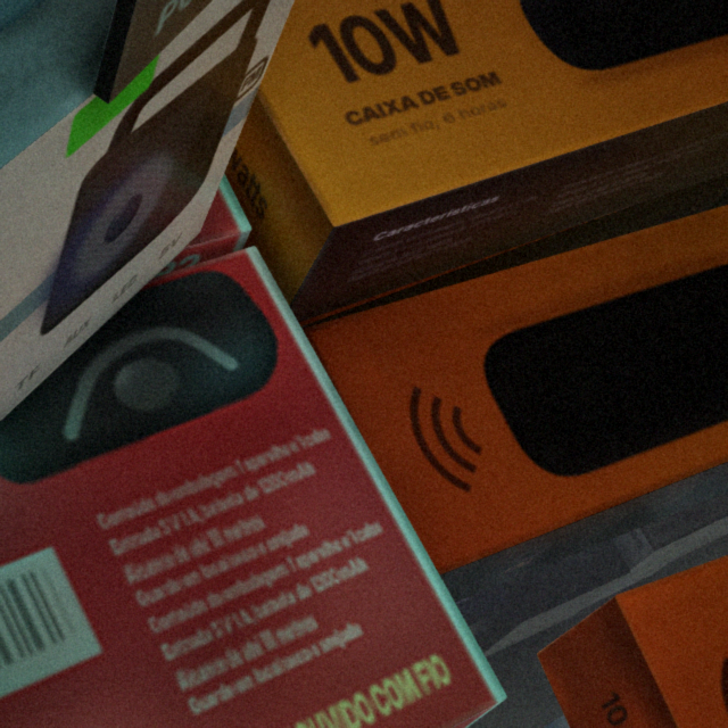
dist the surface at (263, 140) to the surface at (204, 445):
6.6 cm
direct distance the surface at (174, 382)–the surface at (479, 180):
7.8 cm
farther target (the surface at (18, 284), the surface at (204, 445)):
the surface at (204, 445)
